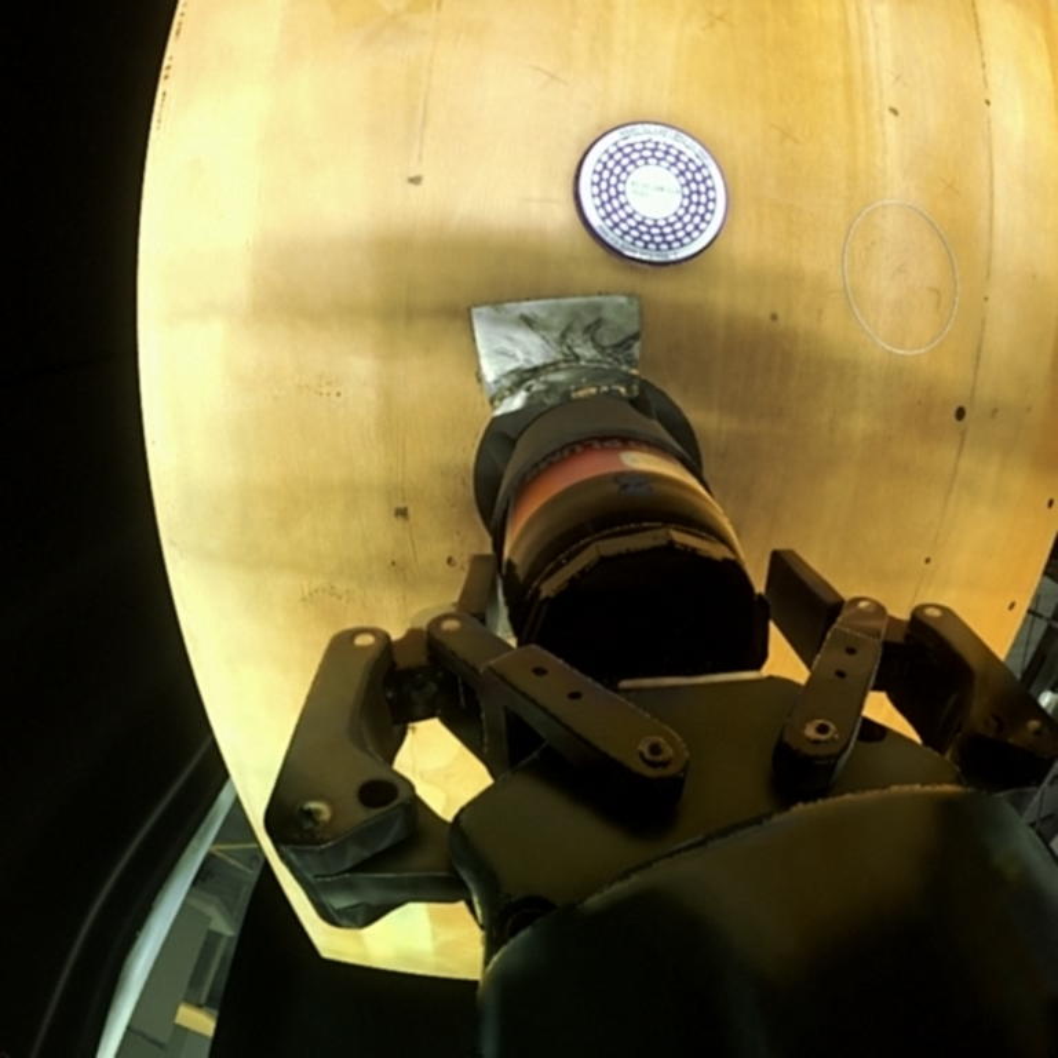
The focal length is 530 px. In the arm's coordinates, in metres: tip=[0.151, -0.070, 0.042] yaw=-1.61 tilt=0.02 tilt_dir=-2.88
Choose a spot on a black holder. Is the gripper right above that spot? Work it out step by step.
Black holder: at (496, 474)
Where the gripper would land: (603, 491)
Offset right in the image ≈ -0.047 m
Offset up in the image ≈ 0.009 m
Image right, in the arm's axes = (cos(yaw), sin(yaw)) = (cos(-1.61), sin(-1.61)) = (-0.039, -0.999)
Image up, in the arm's axes = (-sin(yaw), cos(yaw)) = (0.999, -0.039)
Move = offset right × image right + offset up × image up = -0.047 × (-0.039, -0.999) + 0.009 × (0.999, -0.039) = (0.011, 0.047) m
Goal = tip + move = (0.151, -0.070) + (0.011, 0.047) = (0.162, -0.023) m
Length of the move = √(0.011² + 0.047²) = 0.048 m
Lined up (within 0.02 m)? 0.048 ≥ 0.02, so no
